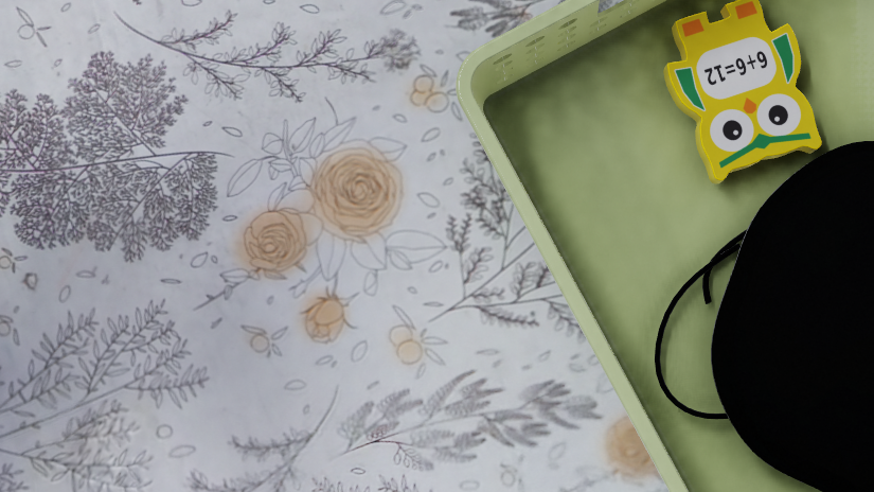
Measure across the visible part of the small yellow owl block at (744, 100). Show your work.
Real size ≈ 6.1 cm
Endpoints: (718, 21), (763, 159)
Apparent size = √((763 - 718)² + (159 - 21)²) = 145 px
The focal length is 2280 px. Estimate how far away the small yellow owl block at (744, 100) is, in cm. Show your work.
Distance = focal length · real size / apparent size = 2280 · 6.1 / 145 = 95.9 cm
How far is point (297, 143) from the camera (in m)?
0.981
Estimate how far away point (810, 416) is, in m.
0.921
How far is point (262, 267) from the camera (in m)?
0.977
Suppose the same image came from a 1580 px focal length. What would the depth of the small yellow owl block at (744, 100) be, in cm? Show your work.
Distance = focal length · real size / apparent size = 1580 · 6.1 / 145 = 66.5 cm
